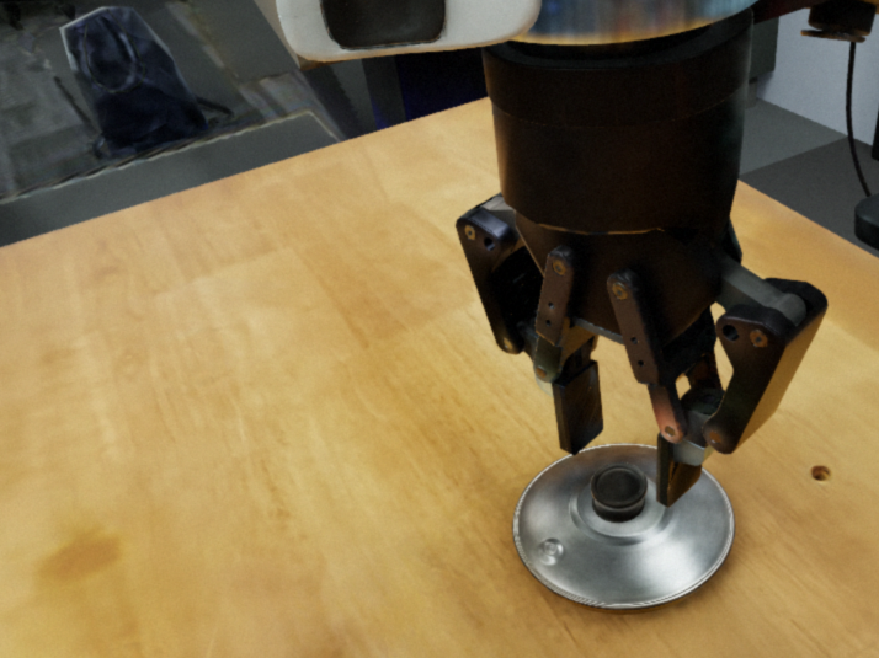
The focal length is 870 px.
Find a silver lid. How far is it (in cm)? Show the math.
Position in the image: (575, 527)
Edges: (512, 528), (734, 528)
Size in pixels = 734 − 512 = 222 px
Physical size ≈ 9.5 cm
Depth = focal length × physical size ÷ size in pixels = 870 × 9.5 ÷ 222 = 37.2 cm
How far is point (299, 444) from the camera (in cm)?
45.1
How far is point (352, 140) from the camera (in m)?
0.736
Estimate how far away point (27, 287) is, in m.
0.608
